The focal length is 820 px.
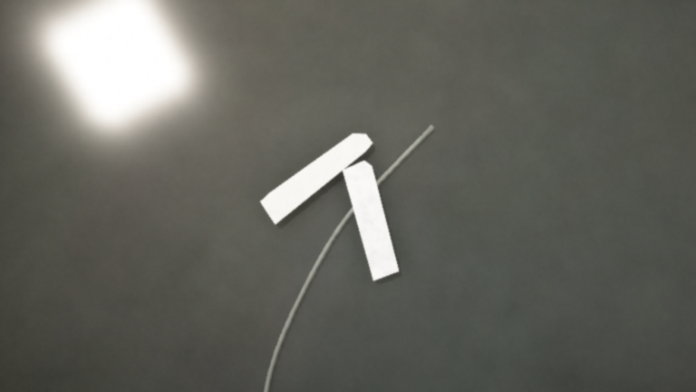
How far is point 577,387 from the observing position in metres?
0.204

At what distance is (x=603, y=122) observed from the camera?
8.46 inches

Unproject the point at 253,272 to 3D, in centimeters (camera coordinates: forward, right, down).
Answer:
(21.2, -2.5, 2.0)

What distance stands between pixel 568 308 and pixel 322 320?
0.206ft

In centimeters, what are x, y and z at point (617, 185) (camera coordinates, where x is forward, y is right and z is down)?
(21.2, 7.0, -0.3)

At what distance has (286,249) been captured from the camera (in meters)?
0.213

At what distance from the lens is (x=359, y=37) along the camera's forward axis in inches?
8.71

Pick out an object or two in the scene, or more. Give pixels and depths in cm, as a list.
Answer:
- white scrap (349,148): 21.3 cm

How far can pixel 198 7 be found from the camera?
22.4 cm

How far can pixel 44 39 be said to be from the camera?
0.737 feet

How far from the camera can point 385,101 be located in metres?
0.218

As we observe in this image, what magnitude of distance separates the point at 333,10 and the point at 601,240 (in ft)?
0.308

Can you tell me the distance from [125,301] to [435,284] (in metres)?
0.080

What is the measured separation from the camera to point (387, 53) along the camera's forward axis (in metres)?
0.220

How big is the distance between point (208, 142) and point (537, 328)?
9.8cm
